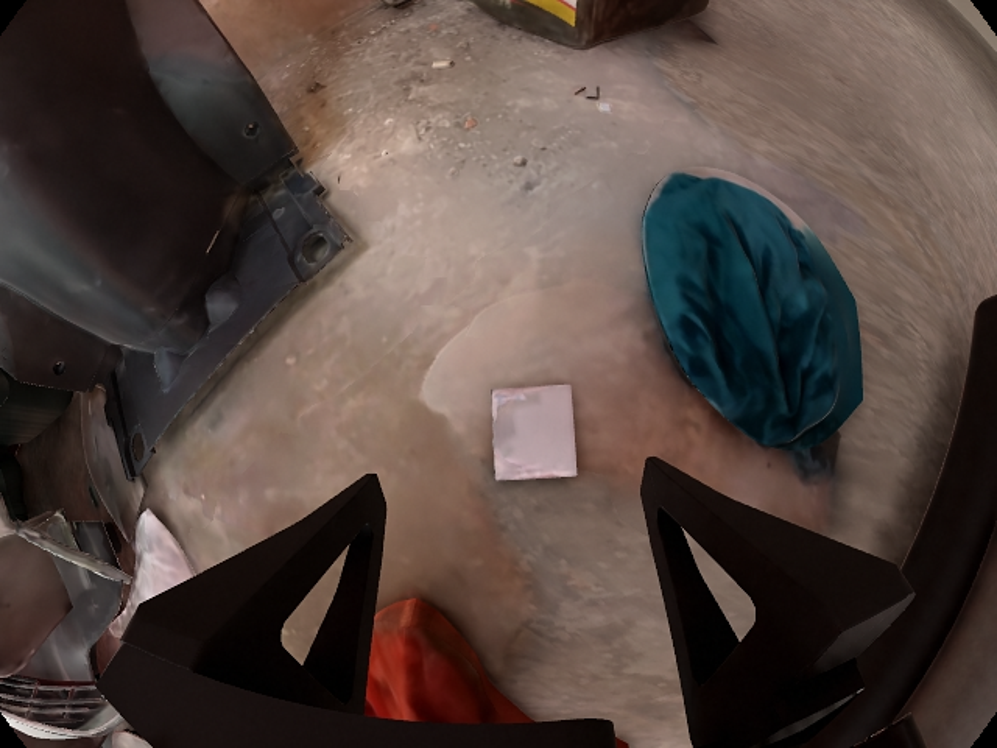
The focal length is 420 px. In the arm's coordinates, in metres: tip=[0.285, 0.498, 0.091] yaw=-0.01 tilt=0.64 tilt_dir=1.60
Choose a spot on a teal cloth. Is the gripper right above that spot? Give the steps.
Teal cloth: at (784, 376)
Going straight down, the gripper lands at: (518, 461)
Error right in the picture ≈ 0.175 m
Error up in the picture ≈ 0.037 m
Picture right, in the arm's axes = (cos(yaw), sin(yaw)) = (cos(-0.01), sin(-0.01)) = (1.000, -0.010)
Picture up, in the arm's axes = (-sin(yaw), cos(yaw)) = (0.010, 1.000)
Move = error right · picture right + error up · picture up = 0.175 · (1.000, -0.010) + 0.037 · (0.010, 1.000) = (0.175, 0.035) m
Goal = tip + move = (0.285, 0.498) + (0.175, 0.035) = (0.460, 0.533) m
Length of the move = √(0.175² + 0.035²) = 0.178 m
Lined up (within 0.02 m)? 0.178 ≥ 0.02, so no
